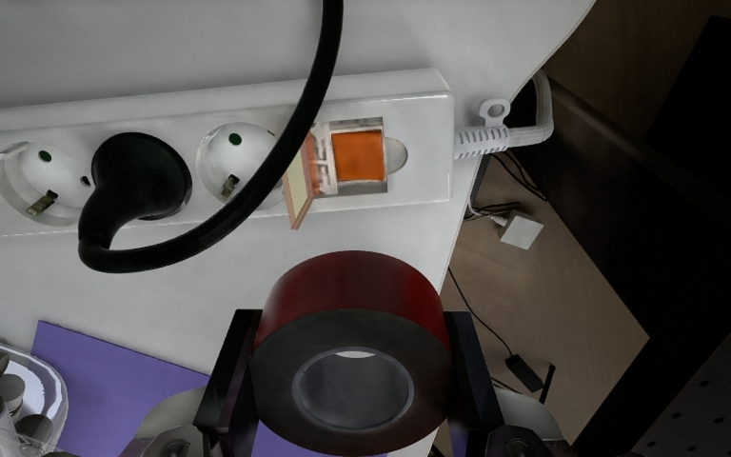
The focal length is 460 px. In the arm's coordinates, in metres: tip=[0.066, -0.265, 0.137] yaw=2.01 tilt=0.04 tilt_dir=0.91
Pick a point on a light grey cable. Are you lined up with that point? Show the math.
Light grey cable: pixel (530, 133)
Spot straight below the gripper: (354, 204)
Error right in the picture ~ 0.081 m
Error up in the picture ~ 0.019 m
Picture right, in the arm's axes = (cos(yaw), sin(yaw)) = (cos(2.01), sin(2.01)) = (-0.425, 0.905)
Picture up, in the arm's axes = (-sin(yaw), cos(yaw)) = (-0.905, -0.425)
Move = error right * picture right + error up * picture up = 0.081 * (-0.425, 0.905) + 0.019 * (-0.905, -0.425) = (-0.052, 0.065) m
New position = tip + move = (0.066, -0.265) + (-0.052, 0.065) = (0.014, -0.200) m
Length of the move = sqrt((-0.052)**2 + 0.065**2) = 0.083 m
Lined up (within 0.02 m)? 0.083 >= 0.02, so no
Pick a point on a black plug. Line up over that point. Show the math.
Black plug: pixel (140, 165)
Spot straight below the gripper: (354, 204)
Error right in the picture ~ -0.082 m
Error up in the picture ~ 0.022 m
Picture right, in the arm's axes = (cos(yaw), sin(yaw)) = (cos(2.01), sin(2.01)) = (-0.425, 0.905)
Picture up, in the arm's axes = (-sin(yaw), cos(yaw)) = (-0.905, -0.425)
Move = error right * picture right + error up * picture up = -0.082 * (-0.425, 0.905) + 0.022 * (-0.905, -0.425) = (0.015, -0.084) m
New position = tip + move = (0.066, -0.265) + (0.015, -0.084) = (0.081, -0.349) m
Length of the move = sqrt(0.015**2 + (-0.084)**2) = 0.085 m
Lined up before moving (within 0.02 m)? 0.085 >= 0.02, so no
